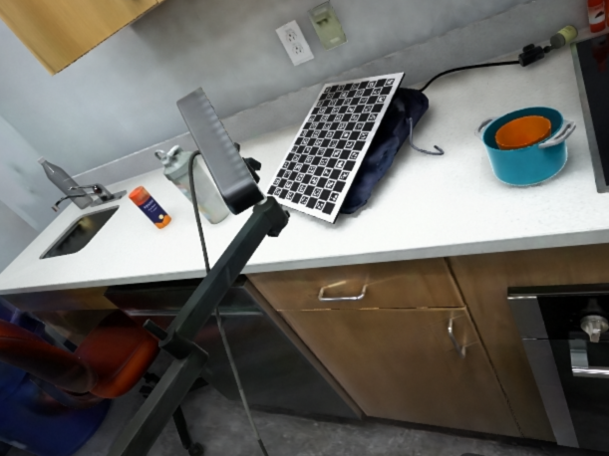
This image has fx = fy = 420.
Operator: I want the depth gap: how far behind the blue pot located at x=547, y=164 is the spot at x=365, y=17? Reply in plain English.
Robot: The range offset of the spot at x=365, y=17 beyond the blue pot located at x=547, y=164 is 0.43 m.
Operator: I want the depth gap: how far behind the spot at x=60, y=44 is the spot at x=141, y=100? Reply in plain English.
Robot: The range offset of the spot at x=141, y=100 beyond the spot at x=60, y=44 is 0.53 m.
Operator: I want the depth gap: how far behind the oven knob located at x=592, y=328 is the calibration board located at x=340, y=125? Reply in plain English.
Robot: The range offset of the calibration board located at x=340, y=125 beyond the oven knob located at x=592, y=328 is 0.35 m.
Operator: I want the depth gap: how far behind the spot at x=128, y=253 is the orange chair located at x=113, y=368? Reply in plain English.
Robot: The range offset of the orange chair located at x=113, y=368 beyond the spot at x=128, y=253 is 0.22 m.
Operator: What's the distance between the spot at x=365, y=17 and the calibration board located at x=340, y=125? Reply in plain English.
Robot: The vector from the spot at x=365, y=17 to the calibration board located at x=340, y=125 has a length of 0.31 m.
